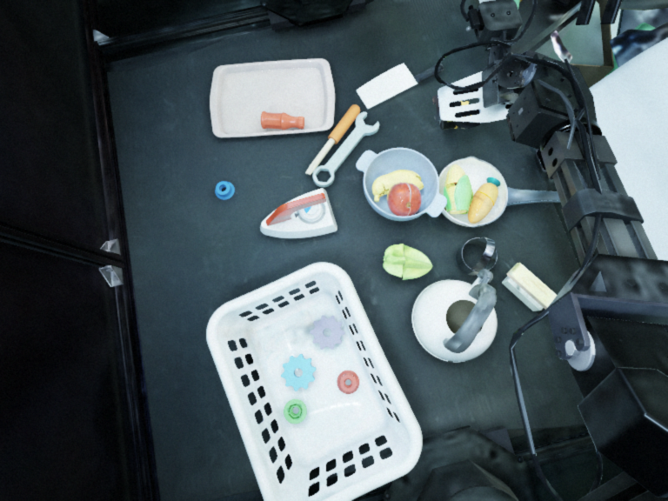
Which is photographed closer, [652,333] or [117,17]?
[652,333]

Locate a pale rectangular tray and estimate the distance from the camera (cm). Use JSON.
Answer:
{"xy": [279, 83], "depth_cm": 66.0}

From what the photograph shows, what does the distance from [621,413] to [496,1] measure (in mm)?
483

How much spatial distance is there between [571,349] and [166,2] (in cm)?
89.3

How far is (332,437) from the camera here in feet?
1.71

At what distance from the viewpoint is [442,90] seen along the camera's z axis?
0.48 meters

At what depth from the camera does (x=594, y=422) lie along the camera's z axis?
19.3 centimetres

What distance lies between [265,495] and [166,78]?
2.320ft

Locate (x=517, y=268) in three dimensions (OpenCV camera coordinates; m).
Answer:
(0.283, 0.027, 0.542)

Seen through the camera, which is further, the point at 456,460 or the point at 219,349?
the point at 456,460

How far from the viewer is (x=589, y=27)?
3.862 ft

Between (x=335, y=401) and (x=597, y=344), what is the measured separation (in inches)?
15.82

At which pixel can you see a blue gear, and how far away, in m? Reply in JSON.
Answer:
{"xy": [291, 368], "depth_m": 0.534}

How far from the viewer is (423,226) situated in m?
0.60

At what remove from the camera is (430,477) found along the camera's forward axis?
0.48 metres

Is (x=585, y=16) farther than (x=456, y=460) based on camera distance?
Yes

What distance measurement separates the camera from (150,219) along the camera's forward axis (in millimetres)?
609

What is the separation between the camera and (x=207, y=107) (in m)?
0.66

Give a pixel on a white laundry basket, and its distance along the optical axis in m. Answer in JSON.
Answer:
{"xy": [357, 411], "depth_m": 0.529}

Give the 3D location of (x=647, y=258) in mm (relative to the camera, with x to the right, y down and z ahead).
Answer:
(209, 5, 235)
